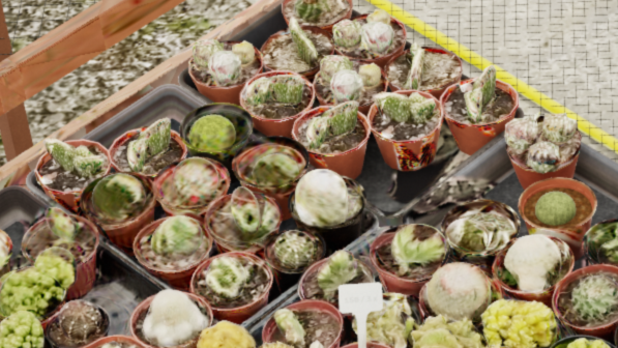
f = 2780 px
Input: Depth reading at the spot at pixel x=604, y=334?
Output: I'd say 3.25 m.
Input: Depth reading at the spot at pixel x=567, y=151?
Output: I'd say 3.48 m.
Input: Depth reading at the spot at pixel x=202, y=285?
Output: I'd say 3.38 m.
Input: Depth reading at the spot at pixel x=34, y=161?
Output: I'd say 3.71 m.
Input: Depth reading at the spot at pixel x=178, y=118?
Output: I'd say 3.70 m.
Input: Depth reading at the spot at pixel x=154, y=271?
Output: I'd say 3.40 m.
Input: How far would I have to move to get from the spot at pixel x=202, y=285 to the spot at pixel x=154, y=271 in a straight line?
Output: 0.07 m
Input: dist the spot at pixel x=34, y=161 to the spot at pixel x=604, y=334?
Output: 0.87 m
